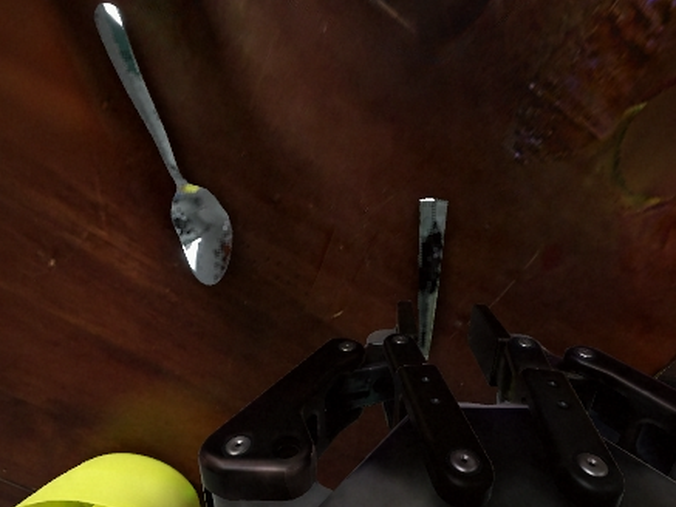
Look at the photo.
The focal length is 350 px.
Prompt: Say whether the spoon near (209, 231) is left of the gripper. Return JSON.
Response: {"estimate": true}

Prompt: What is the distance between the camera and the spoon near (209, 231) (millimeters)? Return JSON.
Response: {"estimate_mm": 197}

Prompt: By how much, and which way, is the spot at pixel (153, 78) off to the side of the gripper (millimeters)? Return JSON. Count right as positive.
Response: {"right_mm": -139}

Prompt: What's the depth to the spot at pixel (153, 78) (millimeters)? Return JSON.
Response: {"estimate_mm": 173}

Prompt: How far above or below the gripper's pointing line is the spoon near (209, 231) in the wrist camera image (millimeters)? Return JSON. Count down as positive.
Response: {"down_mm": -35}

